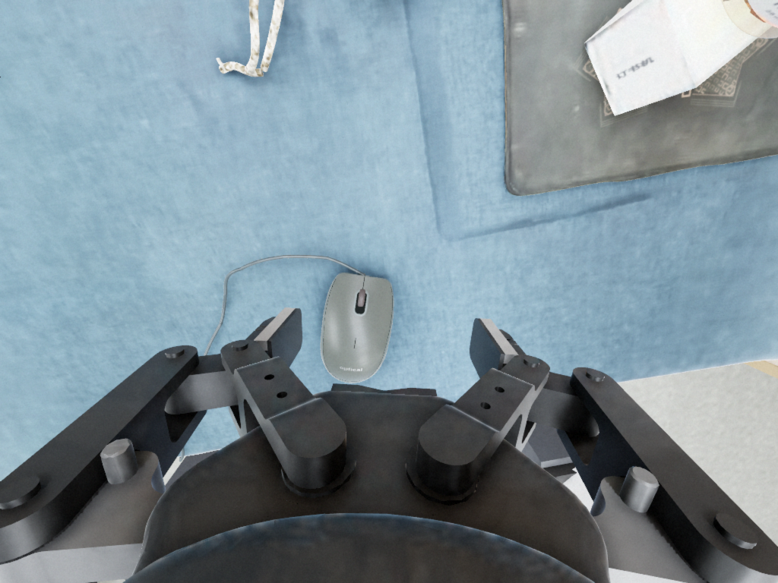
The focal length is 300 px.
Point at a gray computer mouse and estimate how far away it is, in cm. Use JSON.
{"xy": [352, 322], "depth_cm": 24.4}
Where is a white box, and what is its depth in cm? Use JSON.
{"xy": [657, 69], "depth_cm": 18.7}
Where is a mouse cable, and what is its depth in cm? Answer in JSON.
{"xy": [289, 256], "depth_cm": 24.0}
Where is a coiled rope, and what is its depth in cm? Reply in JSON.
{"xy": [254, 7], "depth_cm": 16.4}
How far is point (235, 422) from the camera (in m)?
0.099
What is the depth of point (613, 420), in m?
0.078
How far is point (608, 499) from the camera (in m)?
0.064
